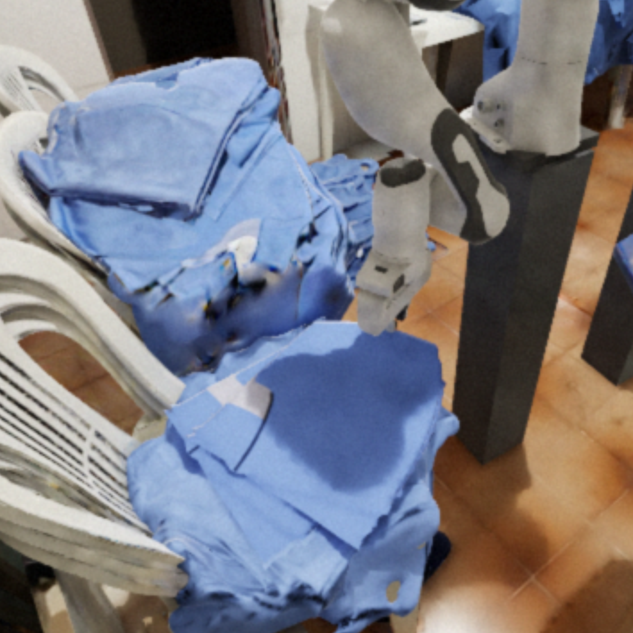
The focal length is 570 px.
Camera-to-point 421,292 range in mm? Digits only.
2000
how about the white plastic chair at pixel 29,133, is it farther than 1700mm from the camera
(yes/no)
No.
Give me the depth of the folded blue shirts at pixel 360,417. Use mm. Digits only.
886
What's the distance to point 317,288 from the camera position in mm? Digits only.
1110
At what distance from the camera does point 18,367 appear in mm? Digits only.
749
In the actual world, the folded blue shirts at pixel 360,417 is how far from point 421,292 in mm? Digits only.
1180
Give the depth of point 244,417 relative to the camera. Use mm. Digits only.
910
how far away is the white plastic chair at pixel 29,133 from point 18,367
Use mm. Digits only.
559
